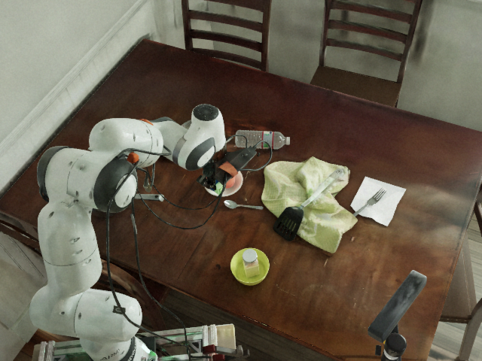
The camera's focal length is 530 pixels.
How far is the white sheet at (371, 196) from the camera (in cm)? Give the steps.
Physical span ≈ 13.8 cm
Edges: (358, 190), (396, 208)
Span in the image = √((396 − 358)² + (208 − 190)²) = 42 px
Depth = focal length × physical span / span in the image = 530 × 13.8 / 42 = 174.1 cm
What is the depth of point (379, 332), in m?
1.035
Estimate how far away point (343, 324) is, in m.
1.563
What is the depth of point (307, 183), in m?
1.816
